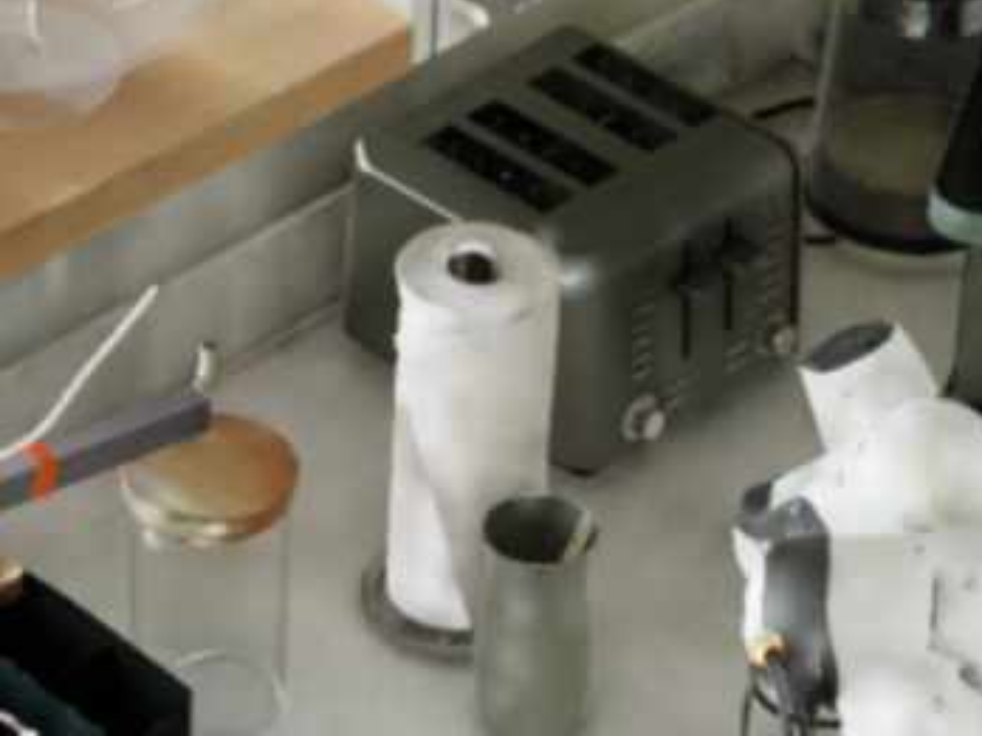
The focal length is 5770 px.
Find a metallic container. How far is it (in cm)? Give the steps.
Location: (540, 602)
Edge pixels: (480, 612), (592, 617)
Size in the image = √((592 - 480)² + (617 - 612)²) = 112 px
Physical size ≈ 7.8 cm
Distance = focal length × physical size / size in the image = 5770 × 7.8 / 112 = 401.8 cm
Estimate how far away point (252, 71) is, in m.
3.762
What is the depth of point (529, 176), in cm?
428.1
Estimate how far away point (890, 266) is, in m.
4.546
